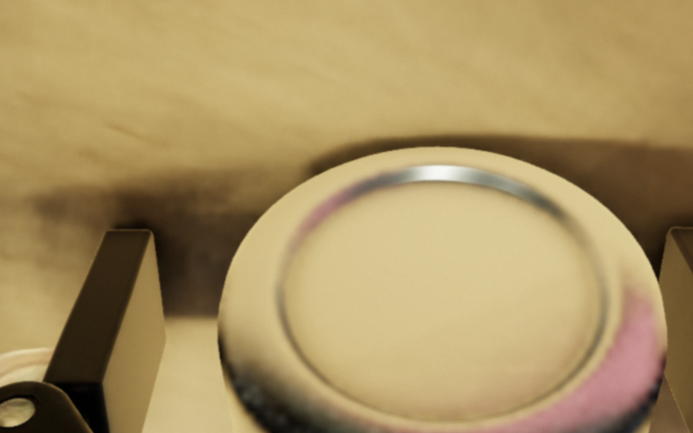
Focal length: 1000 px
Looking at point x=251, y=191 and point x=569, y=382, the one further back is point x=251, y=191.
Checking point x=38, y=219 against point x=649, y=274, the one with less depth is point x=649, y=274.
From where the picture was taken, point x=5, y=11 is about 123 millimetres away.
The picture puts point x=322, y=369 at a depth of 111 millimetres.
